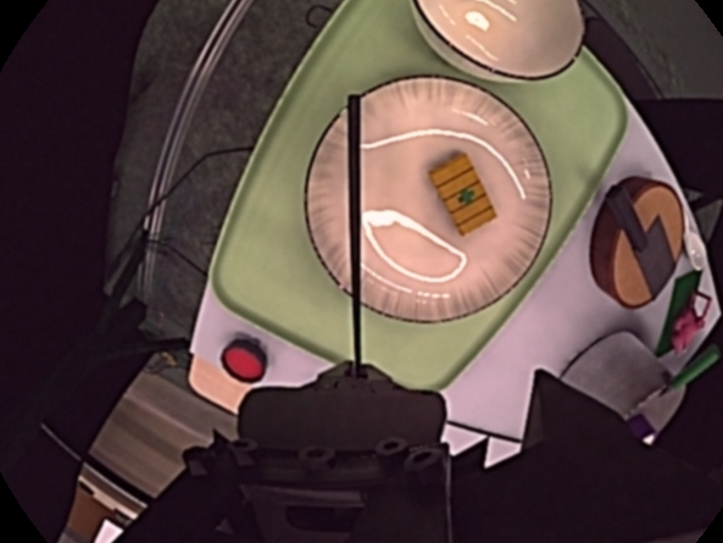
Q1. what depth is the black chopstick at pixel (356, 250) at
Answer in a sentence.
A1. The depth is 6.3 inches.

Q2. Would you say the yellow striped block at pixel (467, 214) is behind pixel (272, 432), depth-wise, from the camera's view?
A2. yes

Q3. Compared with pixel (573, 260), is pixel (571, 14) closer to the camera?
A3. yes

Q4. Guess how far the chopping block at pixel (624, 283) is from the lens. Tell me briefly.
A4. Roughly 8.0 inches.

